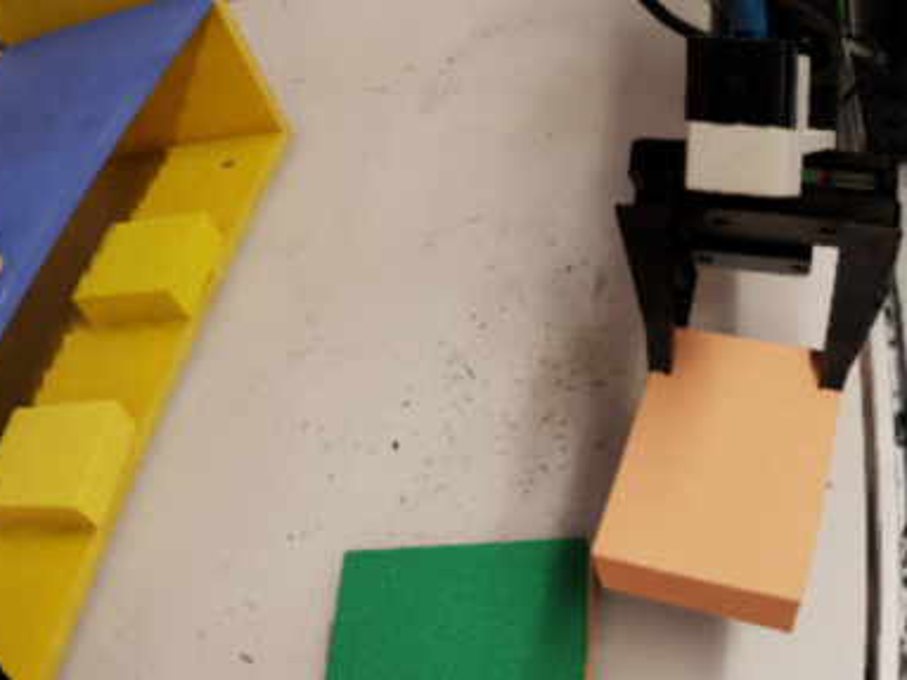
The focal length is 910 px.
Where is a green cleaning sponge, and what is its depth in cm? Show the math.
Position in the image: (462, 598)
Edge pixels: (333, 619), (592, 619)
Apparent size = 592 - 333 = 259 px
Actual size ≈ 11.5 cm
Depth = focal length × actual size / apparent size = 910 × 11.5 / 259 = 40.4 cm
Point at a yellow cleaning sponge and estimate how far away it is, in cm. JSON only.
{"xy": [46, 467], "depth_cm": 49.2}
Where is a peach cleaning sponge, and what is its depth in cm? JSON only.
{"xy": [678, 539], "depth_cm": 28.5}
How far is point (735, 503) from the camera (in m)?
0.28
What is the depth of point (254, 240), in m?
0.61
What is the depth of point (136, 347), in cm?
56.6
